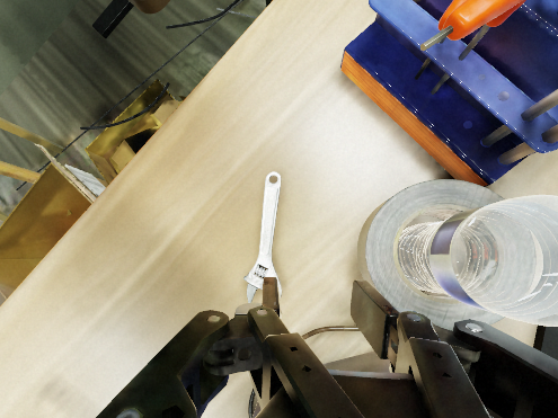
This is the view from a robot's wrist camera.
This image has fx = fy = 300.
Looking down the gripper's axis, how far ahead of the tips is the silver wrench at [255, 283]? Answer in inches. 5.7
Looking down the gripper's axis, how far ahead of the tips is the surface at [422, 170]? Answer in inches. 6.5
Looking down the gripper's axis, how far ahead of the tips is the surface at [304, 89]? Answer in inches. 8.4
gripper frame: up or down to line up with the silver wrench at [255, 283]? down
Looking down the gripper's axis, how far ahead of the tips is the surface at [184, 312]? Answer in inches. 6.2
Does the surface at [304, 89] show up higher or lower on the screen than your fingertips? higher
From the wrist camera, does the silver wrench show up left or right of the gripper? left
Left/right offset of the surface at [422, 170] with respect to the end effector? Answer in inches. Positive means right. +5.4
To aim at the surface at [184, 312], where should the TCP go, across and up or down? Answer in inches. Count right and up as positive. (-4.5, -4.0)
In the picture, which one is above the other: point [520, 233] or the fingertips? point [520, 233]
